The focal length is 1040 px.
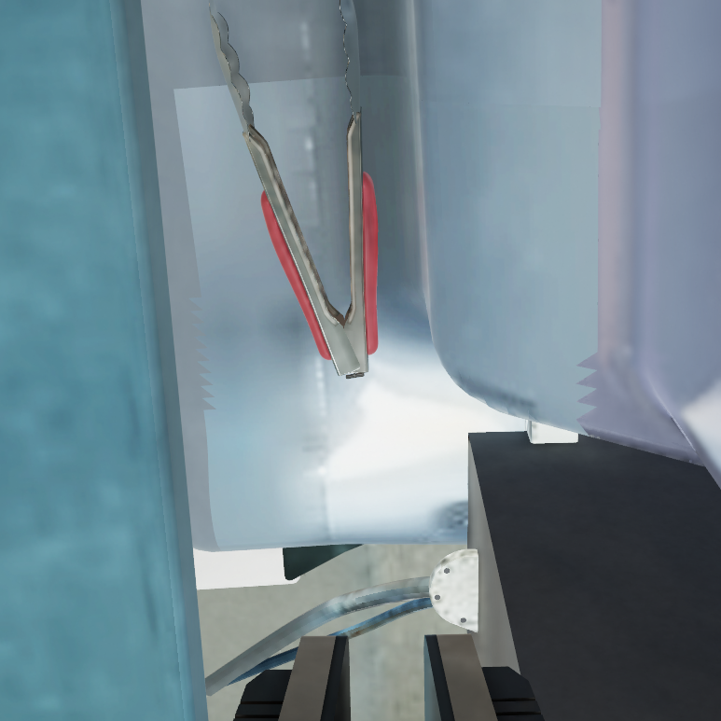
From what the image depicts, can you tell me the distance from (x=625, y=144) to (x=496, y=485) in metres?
0.24

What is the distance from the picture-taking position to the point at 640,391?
0.40m

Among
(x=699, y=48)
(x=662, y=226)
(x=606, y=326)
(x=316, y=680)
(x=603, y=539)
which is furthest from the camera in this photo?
(x=603, y=539)

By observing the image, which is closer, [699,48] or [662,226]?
[699,48]

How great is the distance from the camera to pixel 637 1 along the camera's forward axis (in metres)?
0.35

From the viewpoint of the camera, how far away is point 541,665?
413 millimetres

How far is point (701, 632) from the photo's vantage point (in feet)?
1.41

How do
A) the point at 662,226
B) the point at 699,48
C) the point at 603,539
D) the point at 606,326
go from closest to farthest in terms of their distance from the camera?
the point at 699,48 → the point at 662,226 → the point at 606,326 → the point at 603,539

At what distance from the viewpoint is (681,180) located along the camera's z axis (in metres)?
0.32

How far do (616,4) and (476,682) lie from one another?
29.1 centimetres

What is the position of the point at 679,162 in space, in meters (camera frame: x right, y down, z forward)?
(0.099, -0.061, 0.319)

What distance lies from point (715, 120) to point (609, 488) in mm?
302

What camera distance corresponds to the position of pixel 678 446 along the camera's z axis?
1.316 feet

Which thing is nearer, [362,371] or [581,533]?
[581,533]

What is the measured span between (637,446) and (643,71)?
14.9cm

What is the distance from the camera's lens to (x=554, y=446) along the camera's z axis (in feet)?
1.97

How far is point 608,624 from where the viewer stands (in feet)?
1.44

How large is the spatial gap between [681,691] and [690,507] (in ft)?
0.49

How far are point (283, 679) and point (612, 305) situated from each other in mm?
284

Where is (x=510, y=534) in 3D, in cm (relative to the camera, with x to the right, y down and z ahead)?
(7.4, 8.6, 50.9)

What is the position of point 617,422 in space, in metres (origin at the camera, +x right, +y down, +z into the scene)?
(0.103, 0.025, 0.417)

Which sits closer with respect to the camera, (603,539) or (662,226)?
(662,226)

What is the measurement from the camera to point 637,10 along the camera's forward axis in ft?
1.15
